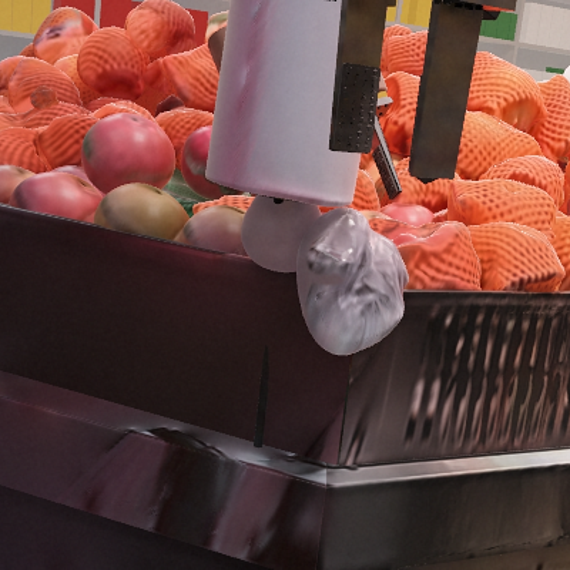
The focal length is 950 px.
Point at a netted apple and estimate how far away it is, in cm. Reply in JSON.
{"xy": [499, 255], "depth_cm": 83.4}
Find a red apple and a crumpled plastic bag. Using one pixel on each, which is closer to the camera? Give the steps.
Red apple: at (121, 136), depth ≈ 85.7 cm
Crumpled plastic bag: at (359, 305), depth ≈ 71.5 cm
Compare the depths: 71.5 < 85.7
Closer: crumpled plastic bag
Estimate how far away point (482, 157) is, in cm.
101.3
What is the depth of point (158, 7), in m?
1.220
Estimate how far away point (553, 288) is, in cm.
84.0
